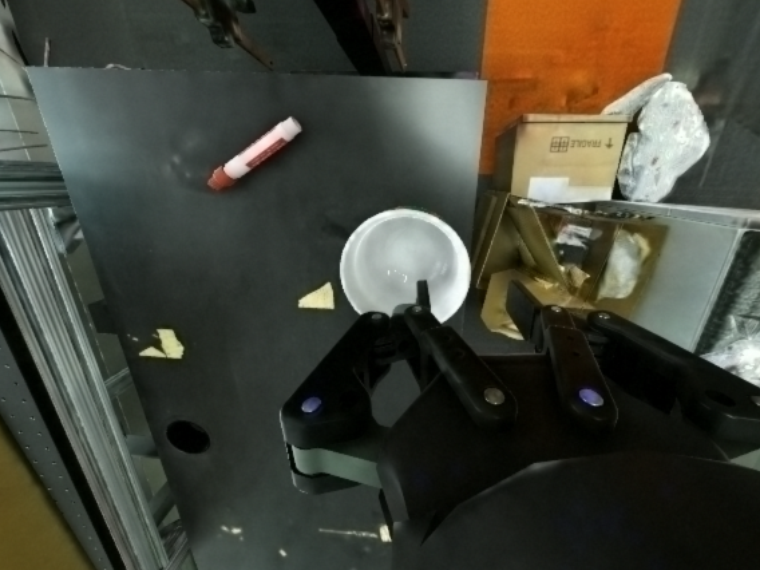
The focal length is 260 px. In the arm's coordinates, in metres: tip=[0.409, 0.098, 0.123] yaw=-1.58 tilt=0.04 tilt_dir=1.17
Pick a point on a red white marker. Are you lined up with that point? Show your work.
Red white marker: pixel (238, 170)
Where the gripper would land: (448, 243)
Offset right in the image: about -0.233 m
Offset up in the image: about 0.081 m
Image right, in the arm's axes = (cos(yaw), sin(yaw)) = (cos(-1.58), sin(-1.58)) = (-0.009, -1.000)
Image up, in the arm's axes = (-sin(yaw), cos(yaw)) = (1.000, -0.009)
Move = offset right * image right + offset up * image up = -0.233 * (-0.009, -1.000) + 0.081 * (1.000, -0.009) = (0.083, 0.232) m
New position = tip + move = (0.409, 0.098) + (0.083, 0.232) = (0.492, 0.330) m
Distance to move = sqrt(0.083^2 + 0.232^2) = 0.246 m
Lined up (within 0.02 m)? 0.246 >= 0.02, so no
